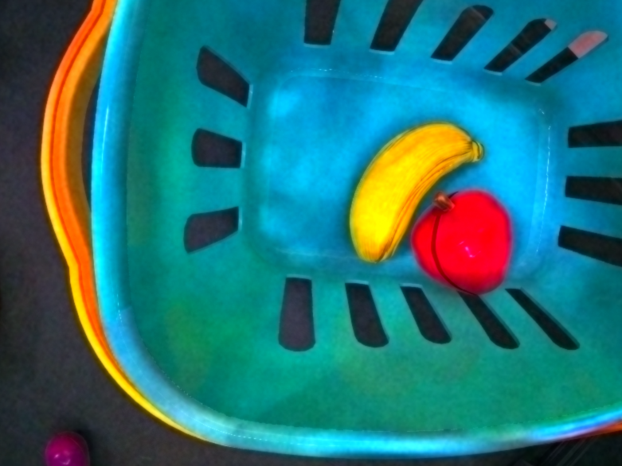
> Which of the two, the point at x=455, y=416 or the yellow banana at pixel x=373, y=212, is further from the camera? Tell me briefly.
Farther: the yellow banana at pixel x=373, y=212
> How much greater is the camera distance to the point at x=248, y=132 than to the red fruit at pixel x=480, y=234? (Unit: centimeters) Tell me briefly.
Around 3.0 centimetres deeper.
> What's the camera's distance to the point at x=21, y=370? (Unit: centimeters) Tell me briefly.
Maybe 23.3 centimetres.
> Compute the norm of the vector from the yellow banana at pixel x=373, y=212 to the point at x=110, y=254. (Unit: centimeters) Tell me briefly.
Best guess: 12.7 centimetres.
